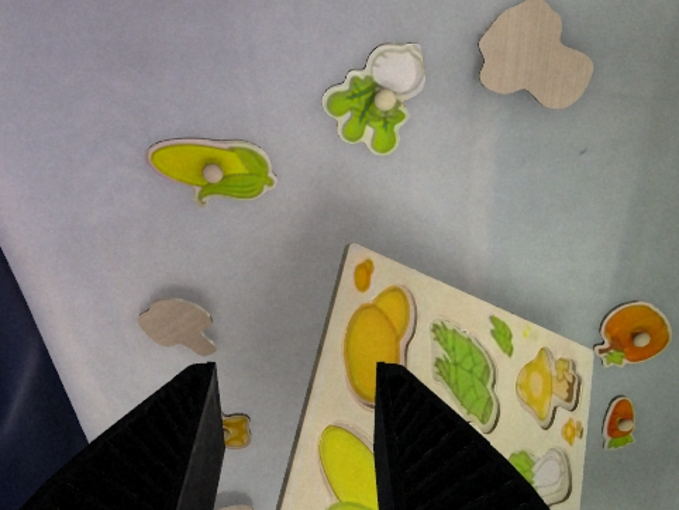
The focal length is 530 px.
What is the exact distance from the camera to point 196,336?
39.6 centimetres

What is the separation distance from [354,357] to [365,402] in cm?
2.5

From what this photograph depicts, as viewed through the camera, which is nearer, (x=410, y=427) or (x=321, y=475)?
(x=410, y=427)

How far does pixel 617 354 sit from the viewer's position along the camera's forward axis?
17.54 inches

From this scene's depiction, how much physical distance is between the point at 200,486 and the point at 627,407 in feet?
1.597

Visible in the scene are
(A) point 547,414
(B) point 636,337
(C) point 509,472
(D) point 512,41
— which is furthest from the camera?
(B) point 636,337

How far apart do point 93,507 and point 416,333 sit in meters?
0.241

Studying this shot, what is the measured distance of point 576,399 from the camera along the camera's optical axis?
0.380m

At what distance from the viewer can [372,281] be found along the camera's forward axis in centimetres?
29.7

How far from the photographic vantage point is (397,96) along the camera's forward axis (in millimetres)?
317

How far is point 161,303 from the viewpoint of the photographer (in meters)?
0.375

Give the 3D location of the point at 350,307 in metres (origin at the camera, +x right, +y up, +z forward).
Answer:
(0.006, -0.028, 0.287)

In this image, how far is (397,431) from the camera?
97mm

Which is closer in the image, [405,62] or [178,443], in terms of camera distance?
[178,443]

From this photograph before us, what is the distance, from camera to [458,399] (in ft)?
1.063

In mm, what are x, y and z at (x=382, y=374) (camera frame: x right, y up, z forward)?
(8, -24, 106)

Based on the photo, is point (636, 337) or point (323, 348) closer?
point (323, 348)

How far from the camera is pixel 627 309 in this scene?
0.419 meters

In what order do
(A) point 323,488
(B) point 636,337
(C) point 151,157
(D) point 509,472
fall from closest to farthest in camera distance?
1. (D) point 509,472
2. (A) point 323,488
3. (C) point 151,157
4. (B) point 636,337

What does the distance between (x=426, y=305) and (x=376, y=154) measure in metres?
0.100

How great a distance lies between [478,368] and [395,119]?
164 millimetres

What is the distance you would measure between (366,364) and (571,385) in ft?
0.573

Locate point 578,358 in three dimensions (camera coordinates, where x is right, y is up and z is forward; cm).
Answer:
(17.0, -7.3, 38.3)
